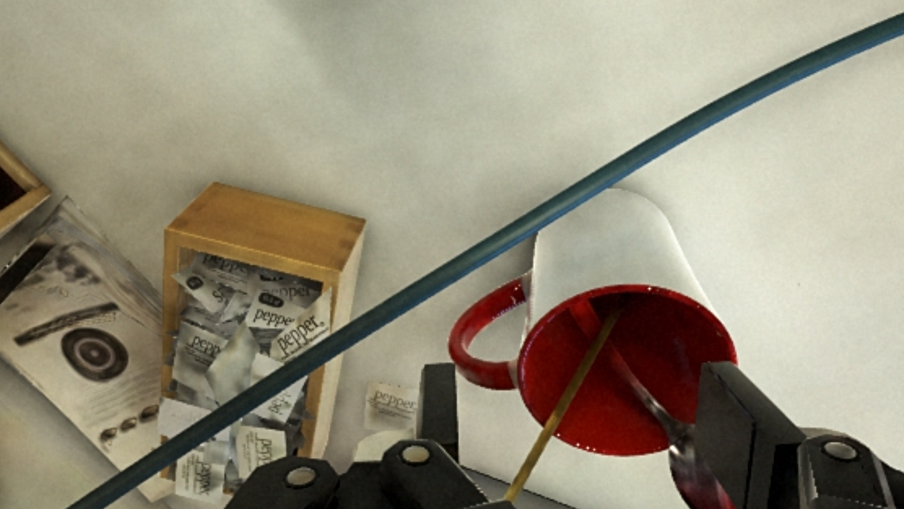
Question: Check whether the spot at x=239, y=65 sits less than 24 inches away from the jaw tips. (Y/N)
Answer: Y

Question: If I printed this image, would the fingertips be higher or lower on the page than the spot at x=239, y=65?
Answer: lower

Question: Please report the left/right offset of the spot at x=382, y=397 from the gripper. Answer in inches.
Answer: 2.6 inches to the left

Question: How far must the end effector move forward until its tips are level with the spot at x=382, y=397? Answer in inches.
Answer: about 10.6 inches

